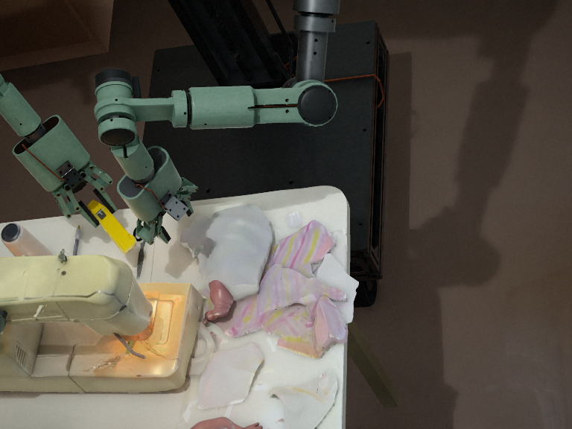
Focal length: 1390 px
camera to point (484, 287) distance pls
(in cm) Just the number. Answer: 309
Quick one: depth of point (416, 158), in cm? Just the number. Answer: 330
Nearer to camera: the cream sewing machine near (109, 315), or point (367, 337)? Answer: cream sewing machine near (109, 315)
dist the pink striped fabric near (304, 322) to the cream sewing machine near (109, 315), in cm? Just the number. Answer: 34
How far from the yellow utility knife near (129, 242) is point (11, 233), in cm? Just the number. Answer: 21
